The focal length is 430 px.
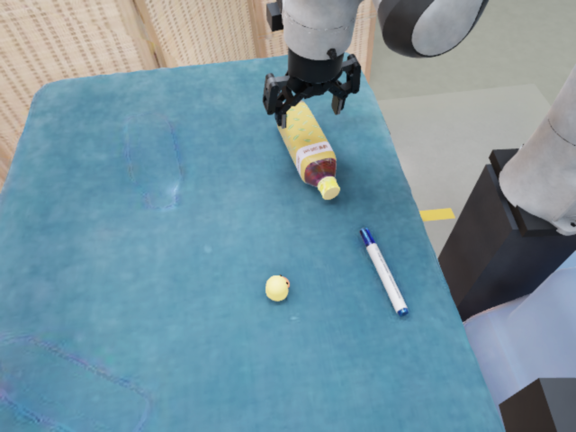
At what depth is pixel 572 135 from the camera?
1.865 feet

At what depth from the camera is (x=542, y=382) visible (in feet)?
0.318

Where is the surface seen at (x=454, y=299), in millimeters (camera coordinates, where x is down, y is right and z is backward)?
(183, 366, -941)

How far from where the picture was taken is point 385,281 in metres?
0.619

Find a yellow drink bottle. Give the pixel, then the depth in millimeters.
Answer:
[309,150], 710 millimeters

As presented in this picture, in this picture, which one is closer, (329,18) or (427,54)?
(427,54)

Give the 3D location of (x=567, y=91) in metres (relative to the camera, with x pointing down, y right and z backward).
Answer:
(-0.163, 0.365, -0.560)

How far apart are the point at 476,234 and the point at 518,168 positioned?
179mm

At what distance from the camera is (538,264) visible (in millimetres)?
782

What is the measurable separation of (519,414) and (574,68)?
59.2cm

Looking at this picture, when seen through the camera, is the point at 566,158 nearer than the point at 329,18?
No

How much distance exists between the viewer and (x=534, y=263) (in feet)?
2.555

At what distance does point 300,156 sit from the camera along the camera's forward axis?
71.2 centimetres

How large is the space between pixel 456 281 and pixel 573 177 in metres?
0.377

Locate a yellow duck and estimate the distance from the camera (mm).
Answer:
(282, 283), 602 mm

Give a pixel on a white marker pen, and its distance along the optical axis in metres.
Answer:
(392,292), 0.606 metres

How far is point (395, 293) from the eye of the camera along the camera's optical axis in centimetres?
60.4

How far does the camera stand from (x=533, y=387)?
0.328 feet

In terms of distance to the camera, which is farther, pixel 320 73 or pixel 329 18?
pixel 320 73

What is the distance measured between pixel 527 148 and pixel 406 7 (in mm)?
373
